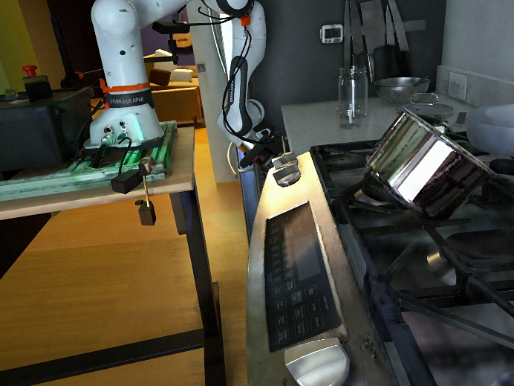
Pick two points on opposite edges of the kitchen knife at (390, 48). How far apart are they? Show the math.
Actual span ≈ 24.0 cm
Edge pixels: (386, 12), (394, 77)
Span in pixels = √((394 - 386)² + (77 - 12)²) = 65 px
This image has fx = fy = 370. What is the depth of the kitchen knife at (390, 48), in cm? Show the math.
Depth = focal length × actual span / span in pixels = 370 × 24.0 / 65 = 136.6 cm
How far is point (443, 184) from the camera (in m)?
0.484
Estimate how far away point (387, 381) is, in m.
0.311
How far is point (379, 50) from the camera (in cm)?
143.3
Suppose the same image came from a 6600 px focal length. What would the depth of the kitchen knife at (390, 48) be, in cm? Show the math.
Depth = focal length × actual span / span in pixels = 6600 × 24.0 / 65 = 2436.9 cm
